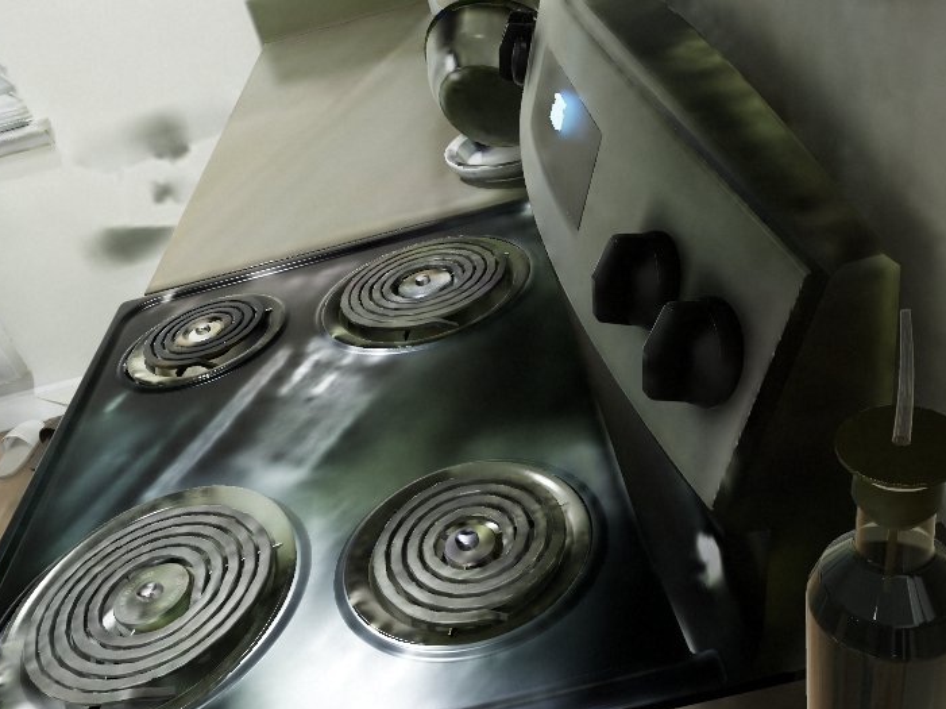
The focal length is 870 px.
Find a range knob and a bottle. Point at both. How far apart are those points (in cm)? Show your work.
Range knob: at (648, 272), depth ≈ 45.2 cm
Bottle: at (896, 675), depth ≈ 33.8 cm
Offset in the image plane ≈ 19.3 cm
Depth offset = 45.2 - 33.8 = 11.4 cm
Straight-line distance = √(offset in the image plane² + depth offset²) = √(19.3² + 11.4²) = 22.4 cm
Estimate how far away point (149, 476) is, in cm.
79.9
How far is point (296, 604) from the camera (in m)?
0.625
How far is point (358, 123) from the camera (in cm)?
151.3
